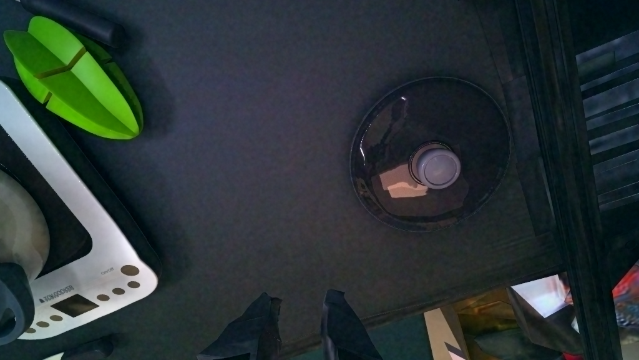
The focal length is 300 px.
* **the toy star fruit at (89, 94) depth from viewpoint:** 7.1 inches
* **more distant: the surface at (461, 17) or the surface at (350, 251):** The surface at (350, 251)
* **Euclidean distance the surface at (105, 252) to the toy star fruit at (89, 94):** 4.3 inches
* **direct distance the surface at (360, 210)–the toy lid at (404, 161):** 2.2 inches
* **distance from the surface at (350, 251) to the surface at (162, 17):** 8.5 inches
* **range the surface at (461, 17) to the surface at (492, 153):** 3.6 inches
